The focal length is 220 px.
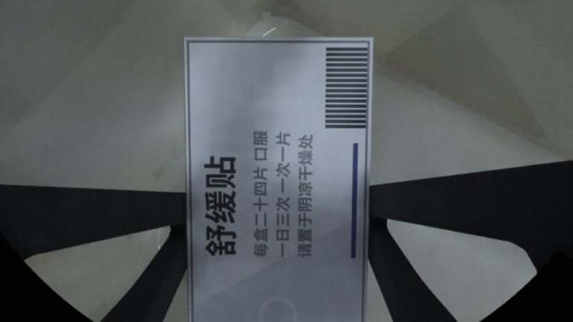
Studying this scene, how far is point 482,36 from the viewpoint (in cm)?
9.8

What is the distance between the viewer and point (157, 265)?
0.218 ft

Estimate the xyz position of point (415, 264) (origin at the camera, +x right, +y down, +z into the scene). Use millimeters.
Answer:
(84, 68, 145)

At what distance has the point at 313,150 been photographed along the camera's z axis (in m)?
0.07

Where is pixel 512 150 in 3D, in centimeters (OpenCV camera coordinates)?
(14.8, -0.7, 14.7)

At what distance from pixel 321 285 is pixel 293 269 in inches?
0.43

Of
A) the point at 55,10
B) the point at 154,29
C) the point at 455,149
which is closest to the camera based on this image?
the point at 55,10

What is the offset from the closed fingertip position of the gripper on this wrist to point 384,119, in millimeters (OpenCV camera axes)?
(68, -46, 58)

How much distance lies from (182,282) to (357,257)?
0.383 feet

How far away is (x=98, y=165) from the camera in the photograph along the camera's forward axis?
0.09 meters

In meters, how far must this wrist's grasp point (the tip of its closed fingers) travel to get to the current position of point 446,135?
0.13

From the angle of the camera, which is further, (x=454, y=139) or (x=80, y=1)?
(x=454, y=139)

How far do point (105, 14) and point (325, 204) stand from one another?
9.2cm

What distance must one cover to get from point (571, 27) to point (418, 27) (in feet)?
0.17

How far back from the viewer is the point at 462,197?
0.123 ft

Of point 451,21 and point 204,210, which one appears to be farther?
point 451,21

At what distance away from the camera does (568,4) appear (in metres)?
0.07

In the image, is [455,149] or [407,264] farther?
[455,149]

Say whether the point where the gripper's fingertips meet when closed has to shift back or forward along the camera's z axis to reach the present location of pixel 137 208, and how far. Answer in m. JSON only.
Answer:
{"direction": "back", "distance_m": 0.037}

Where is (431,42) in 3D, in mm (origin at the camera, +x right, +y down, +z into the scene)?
(74, -60, 113)

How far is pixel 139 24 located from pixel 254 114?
0.180 ft

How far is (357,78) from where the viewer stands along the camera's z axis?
72 mm

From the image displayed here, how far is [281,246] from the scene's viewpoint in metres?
0.07

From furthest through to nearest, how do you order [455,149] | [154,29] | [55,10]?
1. [455,149]
2. [154,29]
3. [55,10]

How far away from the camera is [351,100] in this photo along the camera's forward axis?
7.3cm

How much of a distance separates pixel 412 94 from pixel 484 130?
2.06 inches

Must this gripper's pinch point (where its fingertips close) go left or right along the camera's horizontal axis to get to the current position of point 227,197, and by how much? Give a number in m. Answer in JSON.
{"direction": "left", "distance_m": 0.017}
